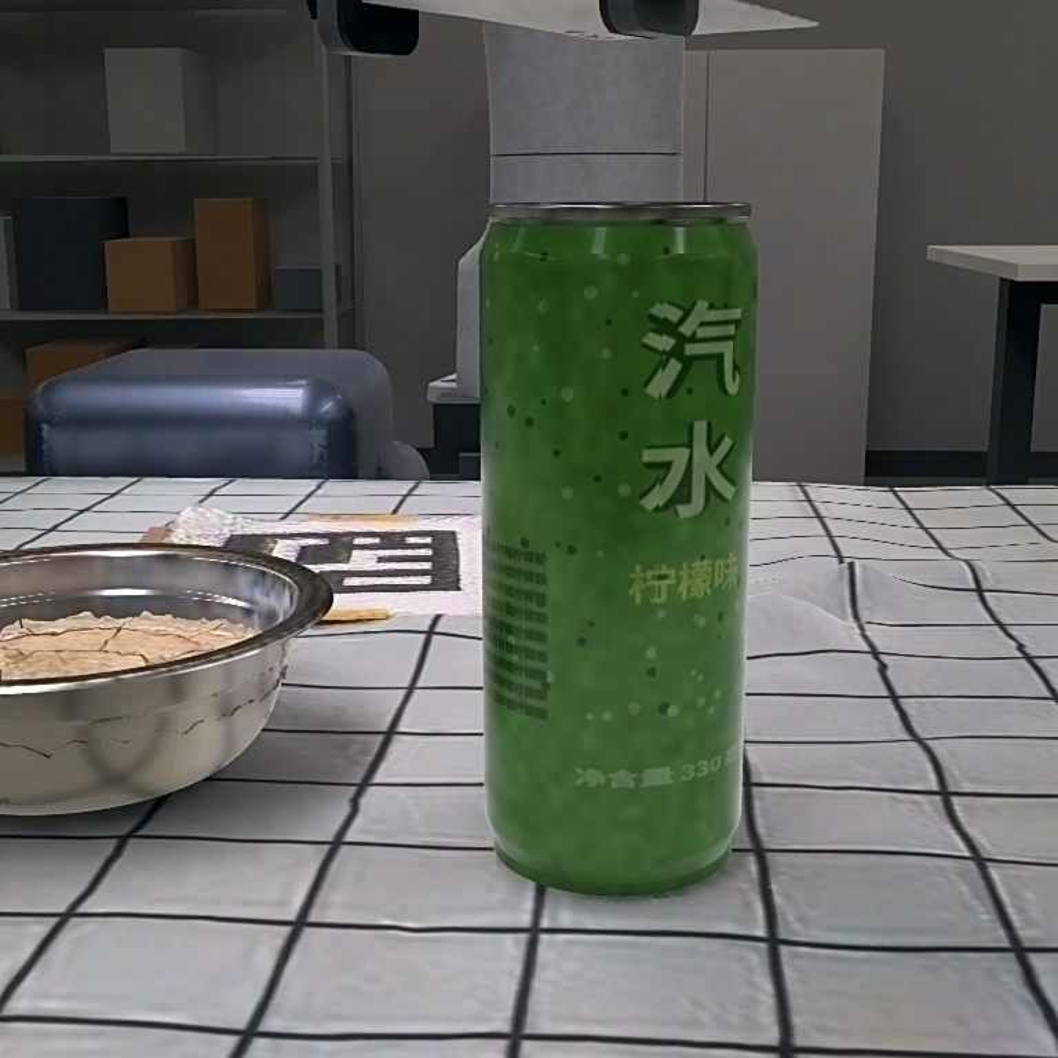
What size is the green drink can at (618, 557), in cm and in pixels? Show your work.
Physical size ≈ 13.8 cm
Edges: (618, 201), (618, 895)
Size in pixels = 895 - 201 = 694 px
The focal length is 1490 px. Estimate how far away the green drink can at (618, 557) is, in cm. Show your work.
Depth = focal length × physical size / size in pixels = 1490 × 13.8 / 694 = 29.6 cm
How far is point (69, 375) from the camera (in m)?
0.924
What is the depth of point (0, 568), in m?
0.421
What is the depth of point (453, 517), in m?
0.637
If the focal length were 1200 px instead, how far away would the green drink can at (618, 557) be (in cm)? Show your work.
Depth = focal length × physical size / size in pixels = 1200 × 13.8 / 694 = 23.9 cm
